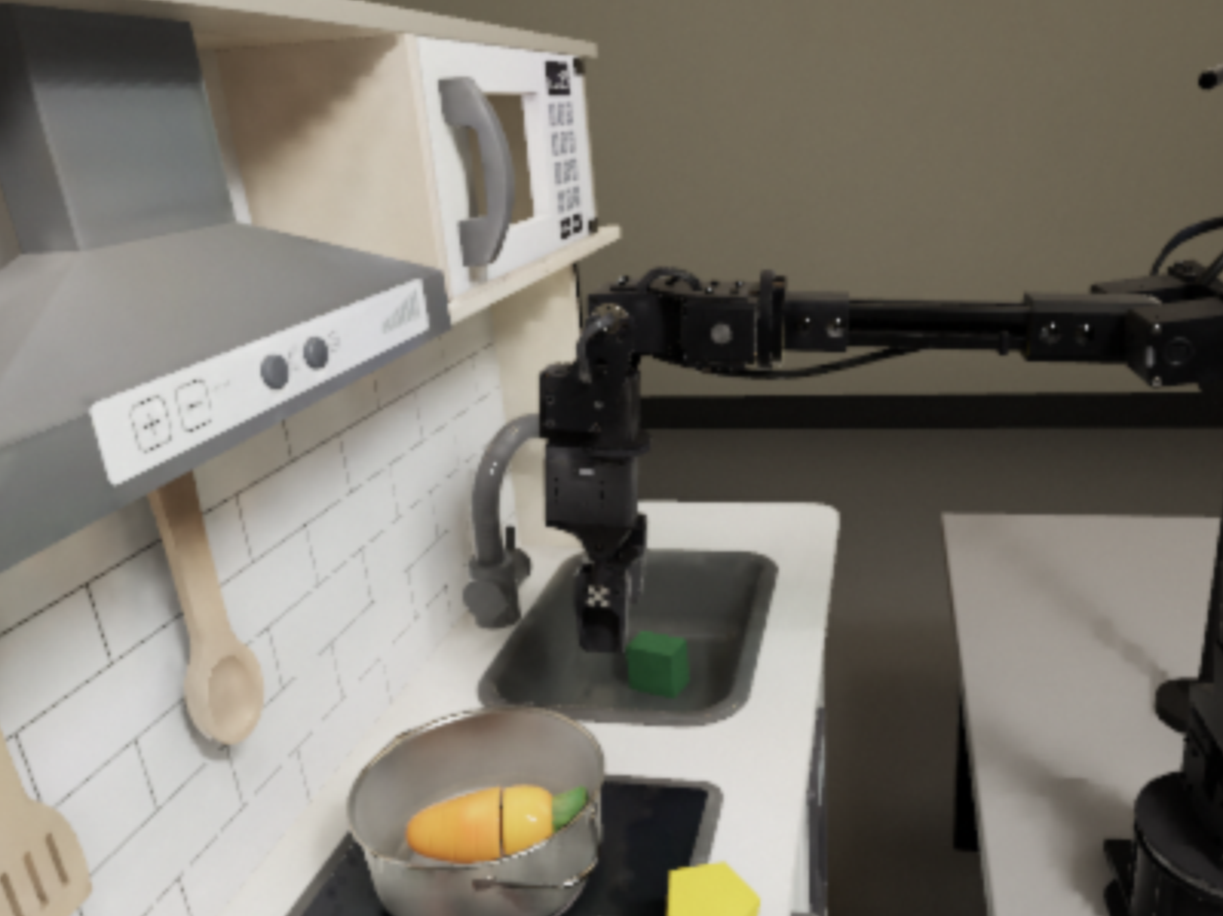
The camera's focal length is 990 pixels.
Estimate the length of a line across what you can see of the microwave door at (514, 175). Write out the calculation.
True span ~ 12.3 cm
Opposite edges: (496, 46), (527, 263)
Span in pixels = sqrt((527 - 496)**2 + (263 - 46)**2) = 219 px
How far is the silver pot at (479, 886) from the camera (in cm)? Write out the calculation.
True span ~ 10.8 cm
Opposite edges: (368, 861), (603, 783)
Span in pixels = sqrt((603 - 368)**2 + (861 - 783)**2) = 248 px
Distance from the camera = focal length * true span / span in pixels = 990 * 10.8 / 248 = 43.1 cm
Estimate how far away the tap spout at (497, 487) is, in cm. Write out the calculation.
True span ~ 10.8 cm
Opposite edges: (477, 559), (517, 416)
Span in pixels = sqrt((517 - 477)**2 + (559 - 416)**2) = 148 px
Distance from the camera = focal length * true span / span in pixels = 990 * 10.8 / 148 = 72.2 cm
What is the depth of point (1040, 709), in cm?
78.6
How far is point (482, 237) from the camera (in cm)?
51.0
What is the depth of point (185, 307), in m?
0.32
